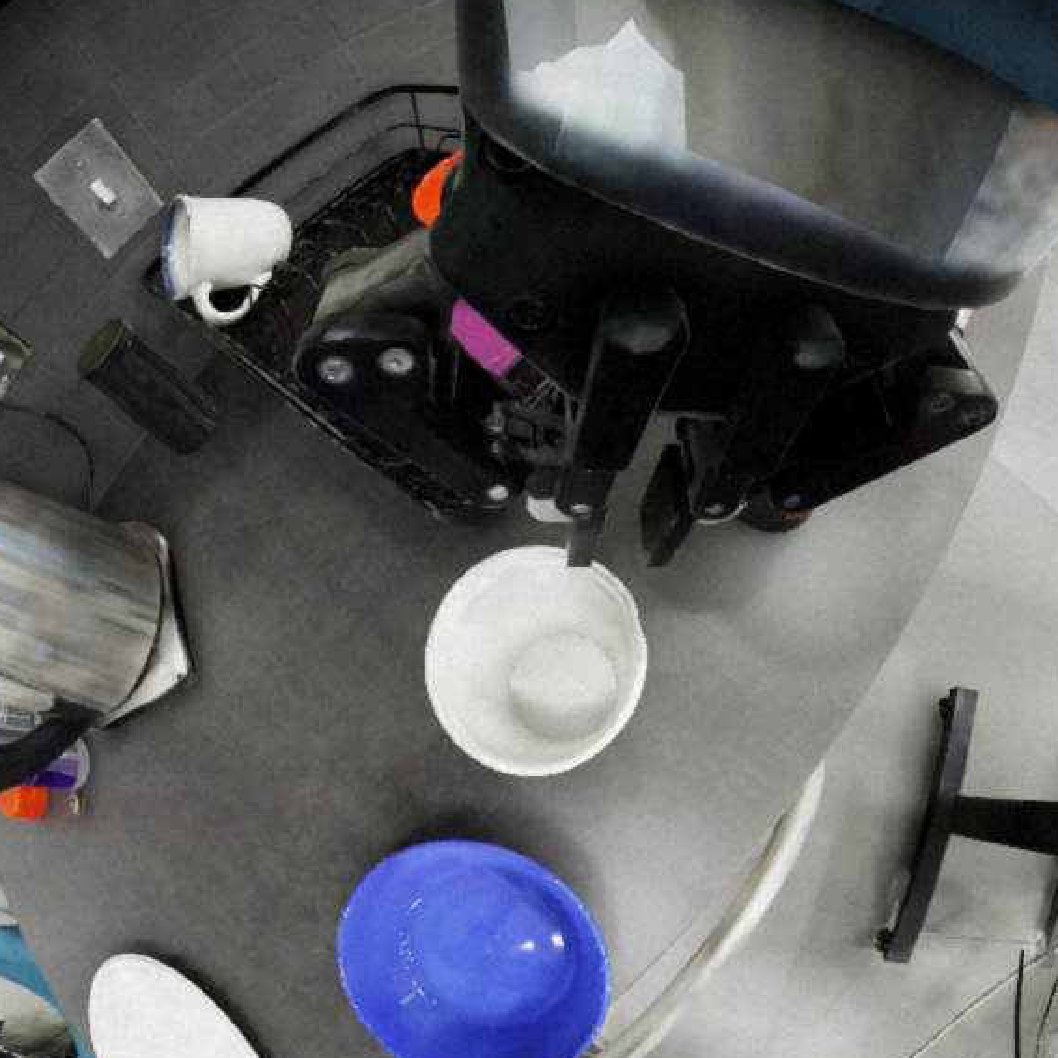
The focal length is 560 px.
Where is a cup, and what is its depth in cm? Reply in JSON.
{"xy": [512, 654], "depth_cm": 27.3}
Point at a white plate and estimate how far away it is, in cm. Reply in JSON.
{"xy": [140, 1019], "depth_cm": 27.8}
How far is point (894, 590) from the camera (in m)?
0.281
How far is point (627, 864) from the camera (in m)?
0.269
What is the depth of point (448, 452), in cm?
10.1
